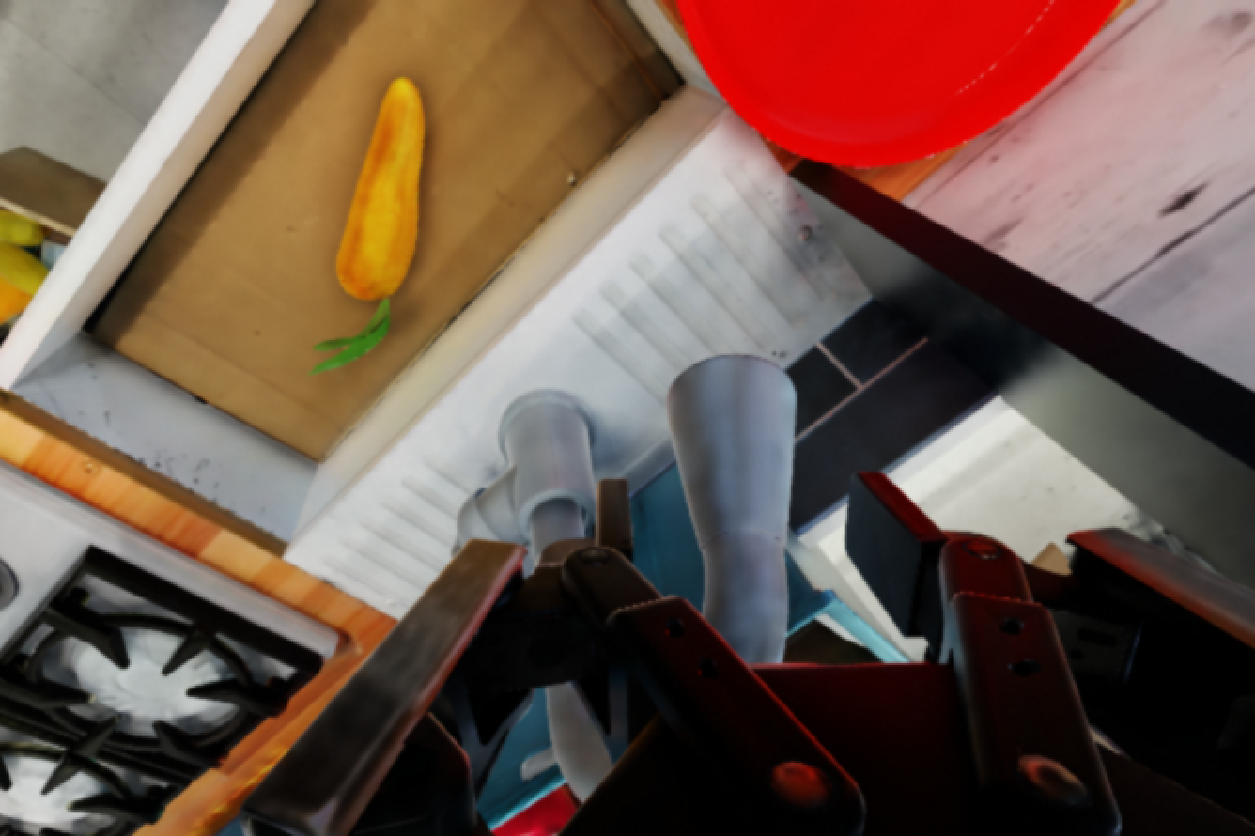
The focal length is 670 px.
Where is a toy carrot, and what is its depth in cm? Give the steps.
Location: (371, 263)
Endpoints: (363, 300), (419, 92)
Span in the image = √((419 − 363)² + (300 − 92)²) = 215 px
Actual span ≈ 10.6 cm
Distance = focal length × actual span / span in the image = 670 × 10.6 / 215 = 33.0 cm
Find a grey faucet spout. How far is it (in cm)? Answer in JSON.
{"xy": [748, 427], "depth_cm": 17.3}
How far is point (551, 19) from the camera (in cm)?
32.4
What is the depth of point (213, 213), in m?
0.349
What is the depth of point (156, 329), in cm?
37.8
